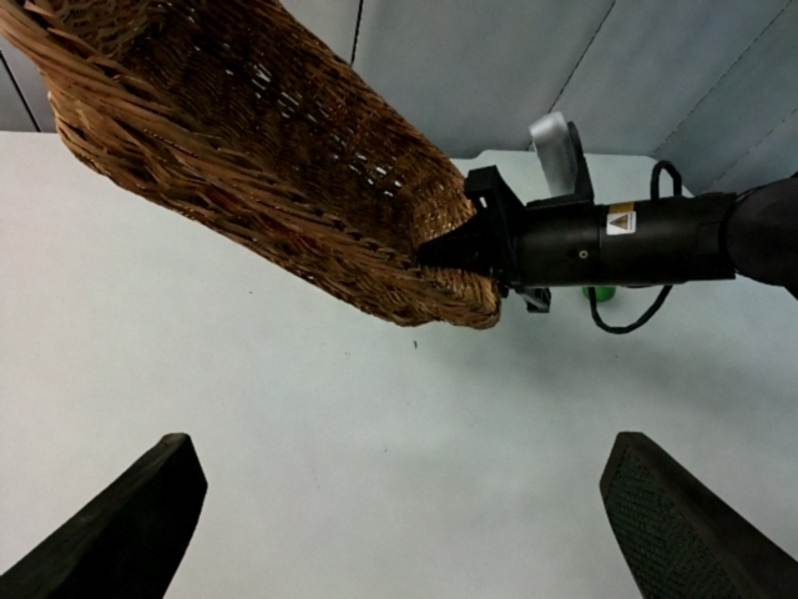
left/right + up/down from the gripper's centerline to the surface at (458, 538)
A. left 5 cm and up 27 cm
B. left 5 cm and down 27 cm
C. right 5 cm and down 27 cm
D. right 5 cm and up 27 cm
C.
With respect to the gripper, is the surface at (246, 141) located on the left or on the right?
A. right
B. left
B.
Work out how the tool tip must move in its own frame to touch the surface at (99, 43).
A. right 15 cm, up 10 cm and forward 16 cm
B. left 15 cm, down 10 cm and forward 16 cm
C. left 15 cm, up 10 cm and forward 16 cm
D. right 15 cm, down 10 cm and forward 16 cm
C.
